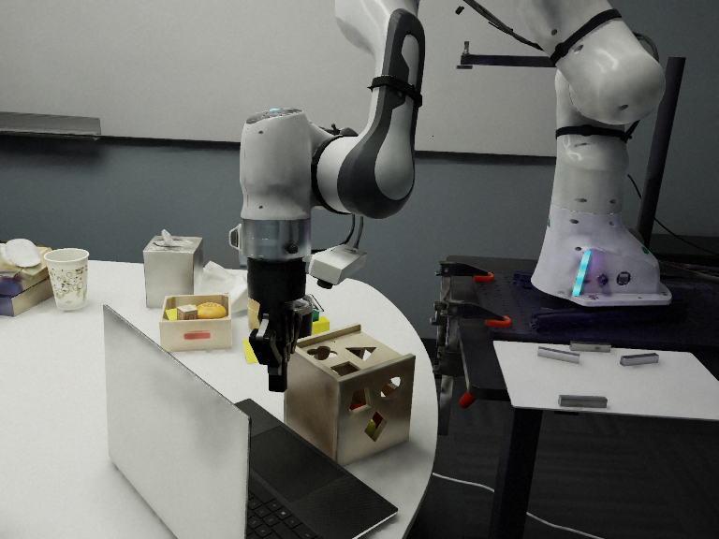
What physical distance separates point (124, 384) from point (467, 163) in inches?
74.81

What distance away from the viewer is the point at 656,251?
2323mm

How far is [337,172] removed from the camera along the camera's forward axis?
784mm

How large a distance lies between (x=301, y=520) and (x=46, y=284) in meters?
0.928

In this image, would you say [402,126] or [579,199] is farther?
[579,199]

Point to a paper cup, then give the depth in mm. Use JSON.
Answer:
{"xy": [63, 267], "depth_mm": 1358}

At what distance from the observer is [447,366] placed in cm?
107.6

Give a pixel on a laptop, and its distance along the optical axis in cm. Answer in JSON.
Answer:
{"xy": [214, 495], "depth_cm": 69.0}

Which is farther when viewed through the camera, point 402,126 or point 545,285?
point 545,285

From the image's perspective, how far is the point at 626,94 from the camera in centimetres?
89.5

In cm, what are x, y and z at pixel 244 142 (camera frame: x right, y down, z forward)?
(-13.7, -15.1, 78.4)

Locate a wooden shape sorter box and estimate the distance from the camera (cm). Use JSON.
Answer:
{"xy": [327, 388], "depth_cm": 90.8}

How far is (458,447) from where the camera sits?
2.181m

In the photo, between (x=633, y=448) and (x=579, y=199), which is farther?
(x=633, y=448)

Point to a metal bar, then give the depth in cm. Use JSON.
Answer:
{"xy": [599, 400], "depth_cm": 82.1}

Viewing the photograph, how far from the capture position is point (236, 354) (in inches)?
49.11

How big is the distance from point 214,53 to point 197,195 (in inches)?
21.56

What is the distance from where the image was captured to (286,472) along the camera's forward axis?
0.897 metres

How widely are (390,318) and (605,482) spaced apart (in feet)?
3.531

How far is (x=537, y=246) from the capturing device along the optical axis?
8.542 feet

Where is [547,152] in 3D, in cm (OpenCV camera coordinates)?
(69.7, -43.3, 244.3)
